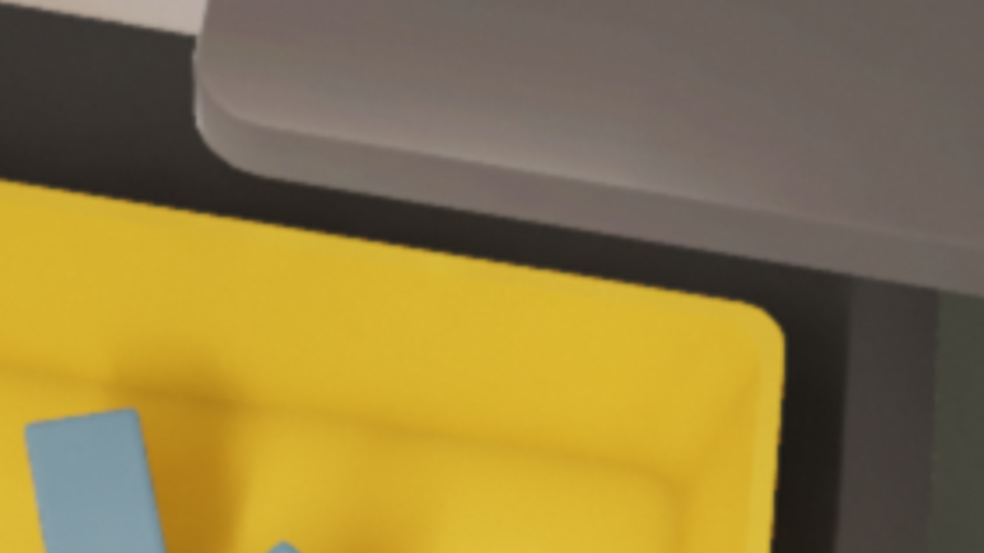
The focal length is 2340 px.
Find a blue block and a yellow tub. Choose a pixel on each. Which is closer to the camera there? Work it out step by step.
Blue block: at (82, 460), depth ~ 56.9 cm
Yellow tub: at (492, 484), depth ~ 65.7 cm
Comparison: 56.9 < 65.7
Closer to the camera: blue block
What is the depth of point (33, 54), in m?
0.693
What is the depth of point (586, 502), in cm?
66.0
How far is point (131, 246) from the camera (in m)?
0.598
